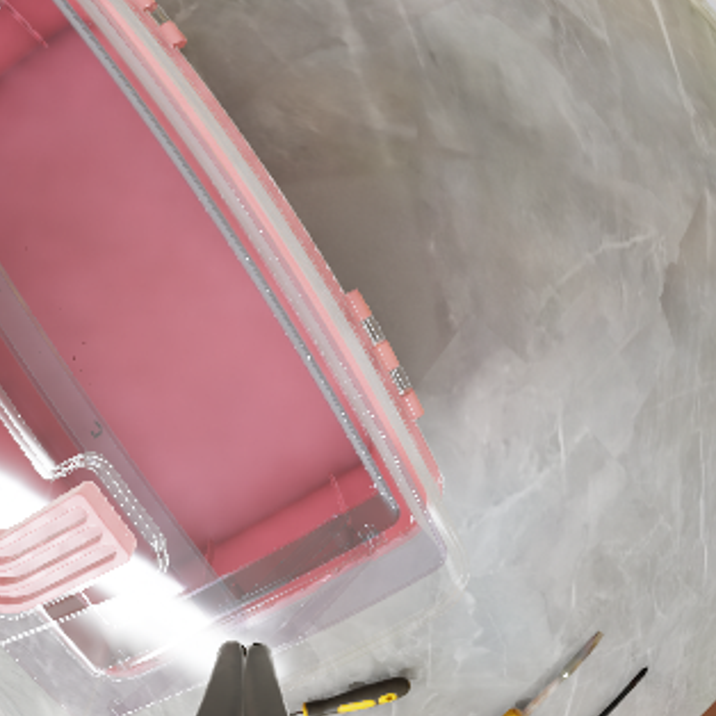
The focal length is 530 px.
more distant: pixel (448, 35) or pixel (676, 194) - Pixel (676, 194)
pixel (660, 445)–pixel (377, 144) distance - 225 mm
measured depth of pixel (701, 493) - 292 mm
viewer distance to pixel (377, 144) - 225 mm
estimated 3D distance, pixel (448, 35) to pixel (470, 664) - 340 mm
